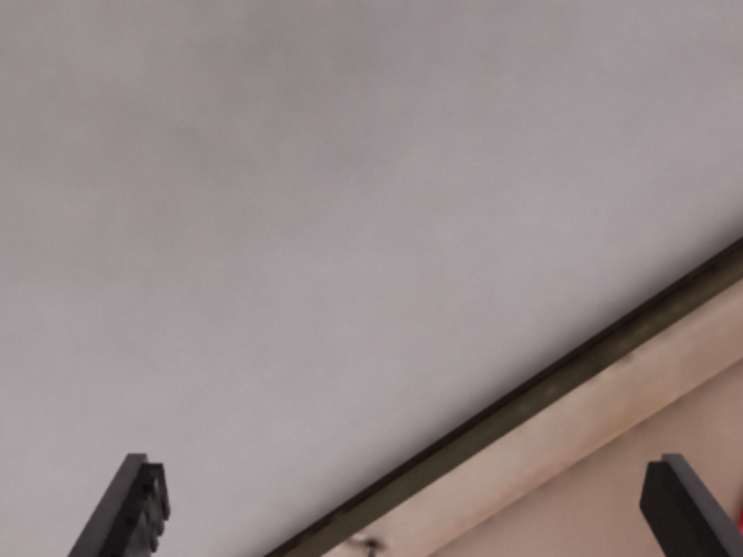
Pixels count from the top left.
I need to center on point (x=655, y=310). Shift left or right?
Right
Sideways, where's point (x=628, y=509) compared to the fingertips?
0.090 meters right
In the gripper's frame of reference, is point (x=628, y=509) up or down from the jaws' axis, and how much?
0.087 meters down
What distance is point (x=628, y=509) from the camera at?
0.243 meters
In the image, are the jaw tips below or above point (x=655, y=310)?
Below
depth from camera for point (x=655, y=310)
0.217 meters
